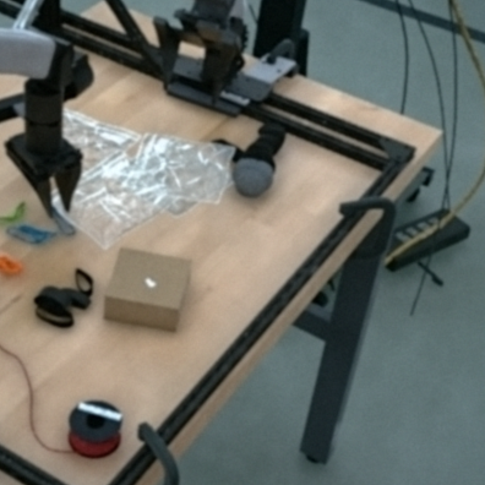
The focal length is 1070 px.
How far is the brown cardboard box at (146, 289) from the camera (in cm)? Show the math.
Actual span ~ 10.8 cm
Edge pixels: (109, 282), (186, 297)
Span in the image = sqrt((186 - 109)**2 + (297 - 282)**2) = 78 px
Depth = focal length * actual span / span in the image = 1070 * 10.8 / 78 = 148.2 cm
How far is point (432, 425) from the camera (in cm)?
257.8
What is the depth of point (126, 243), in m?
1.62
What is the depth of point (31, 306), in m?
1.50
